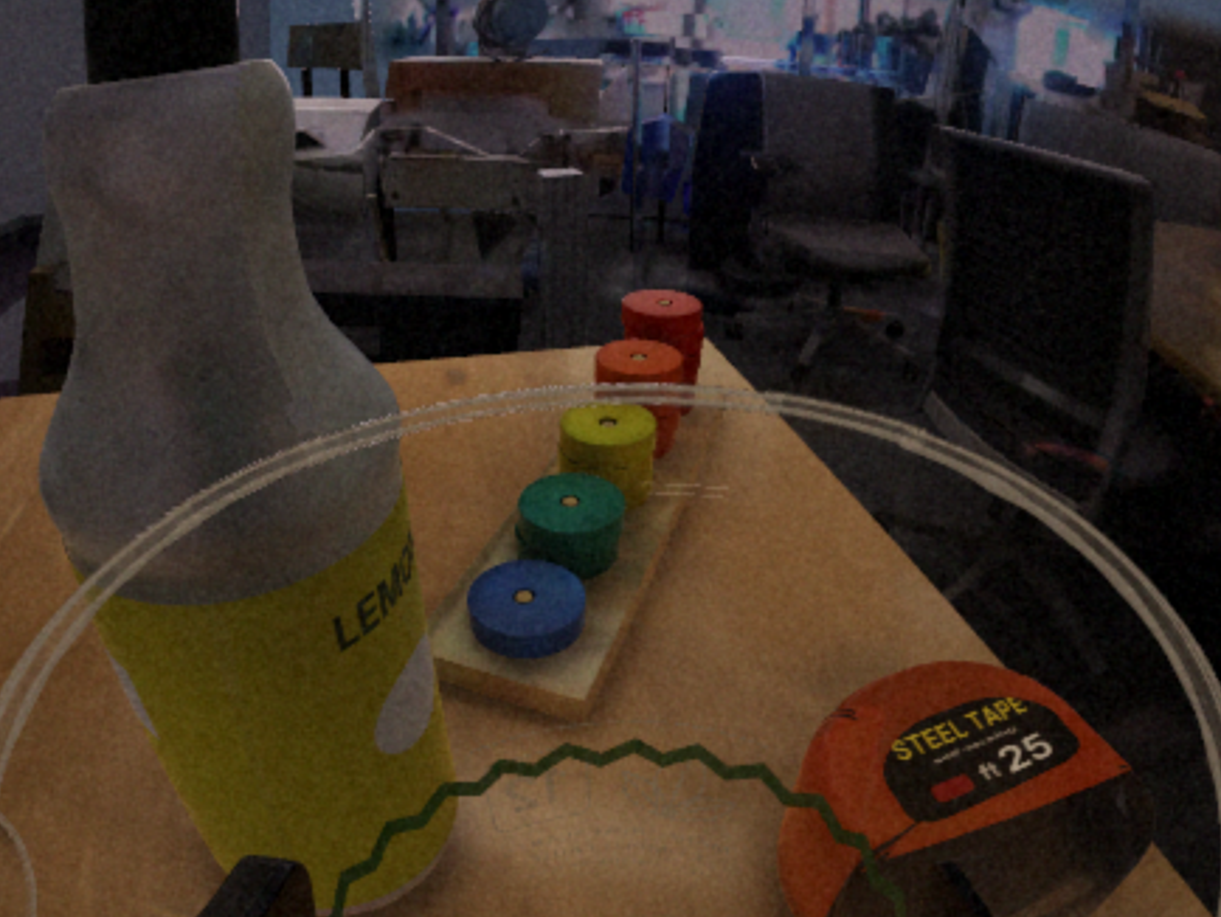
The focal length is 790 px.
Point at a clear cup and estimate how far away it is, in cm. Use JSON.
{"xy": [550, 763], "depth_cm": 9.9}
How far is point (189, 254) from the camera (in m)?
0.098
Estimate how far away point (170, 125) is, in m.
0.089
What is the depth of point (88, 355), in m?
0.101
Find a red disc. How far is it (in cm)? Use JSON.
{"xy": [648, 319], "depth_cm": 34.7}
